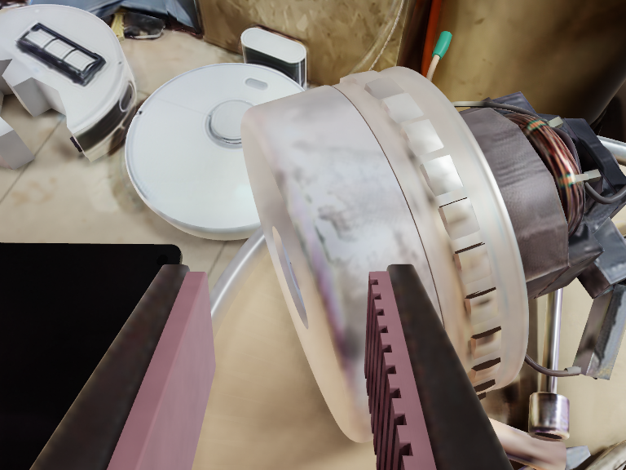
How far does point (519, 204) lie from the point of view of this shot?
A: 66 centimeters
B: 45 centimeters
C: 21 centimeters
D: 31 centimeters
C

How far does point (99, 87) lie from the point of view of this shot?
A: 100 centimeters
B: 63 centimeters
A

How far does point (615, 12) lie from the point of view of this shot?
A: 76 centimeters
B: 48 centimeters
A

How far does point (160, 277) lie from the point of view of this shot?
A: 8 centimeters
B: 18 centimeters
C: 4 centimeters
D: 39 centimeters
A

